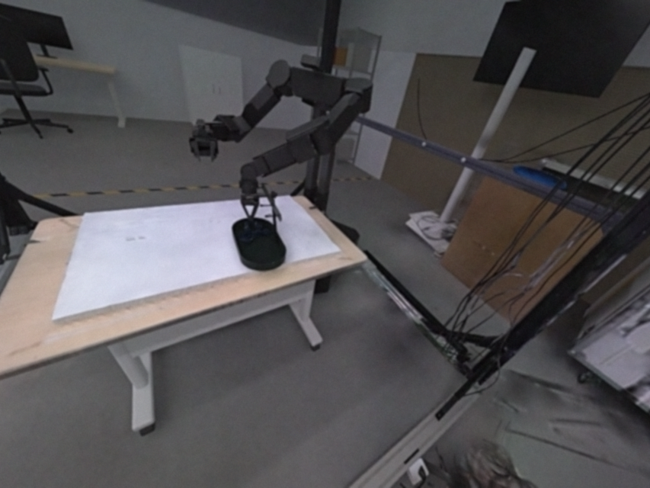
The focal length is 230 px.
the point at (254, 277) distance from the black peg stand @ (274, 251) = 128mm
the black peg stand @ (274, 251) z distance from camera = 867mm
the point at (330, 98) ↔ the point at (226, 285) distance = 914mm
direct distance the point at (20, 260)–the point at (328, 142) = 964mm
